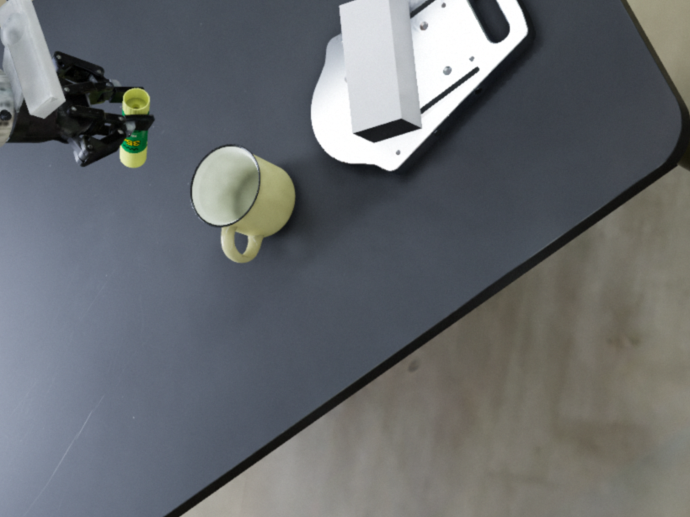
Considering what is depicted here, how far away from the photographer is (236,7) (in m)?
3.088

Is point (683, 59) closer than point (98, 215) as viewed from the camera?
No

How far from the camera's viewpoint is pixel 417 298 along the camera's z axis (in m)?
2.869

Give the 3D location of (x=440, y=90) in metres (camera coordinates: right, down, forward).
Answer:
(0.105, -0.186, 2.885)

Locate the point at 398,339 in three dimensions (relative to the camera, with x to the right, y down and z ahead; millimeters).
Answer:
(59, 89, 2870)

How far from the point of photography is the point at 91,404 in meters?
3.081

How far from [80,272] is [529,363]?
0.766m

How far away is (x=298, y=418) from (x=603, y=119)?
0.480 meters

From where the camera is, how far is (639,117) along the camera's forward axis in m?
2.767

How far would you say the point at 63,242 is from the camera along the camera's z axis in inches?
124.21

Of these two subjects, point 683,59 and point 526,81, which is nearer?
point 526,81

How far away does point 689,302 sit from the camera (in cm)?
351.1

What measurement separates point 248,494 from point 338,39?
105.1 centimetres

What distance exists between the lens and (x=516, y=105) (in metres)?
2.852

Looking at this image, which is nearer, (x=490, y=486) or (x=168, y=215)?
(x=168, y=215)

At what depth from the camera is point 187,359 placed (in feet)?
9.905

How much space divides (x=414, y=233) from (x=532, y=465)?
0.787m
